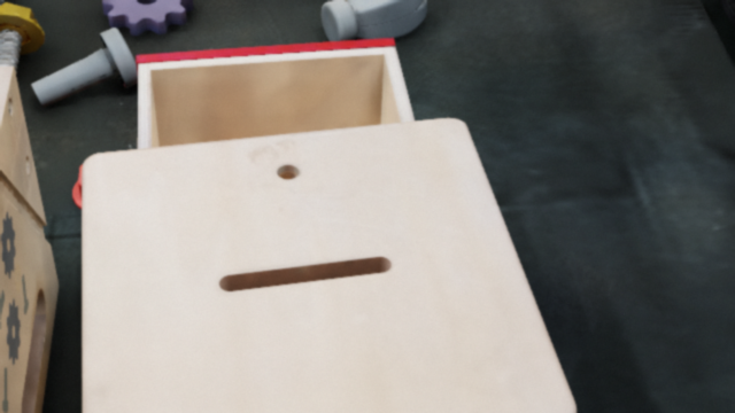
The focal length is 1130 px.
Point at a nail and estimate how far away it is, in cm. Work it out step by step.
Pixel: (68, 80)
Edges: (37, 98), (130, 52)
Apparent span = sqrt((130 - 37)**2 + (98 - 52)**2) = 104 px
Actual span ~ 5.6 cm
Distance = focal length * actual span / apparent span = 1130 * 5.6 / 104 = 60.8 cm
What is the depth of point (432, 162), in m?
0.431
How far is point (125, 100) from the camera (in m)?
0.629
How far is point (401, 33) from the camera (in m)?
0.674
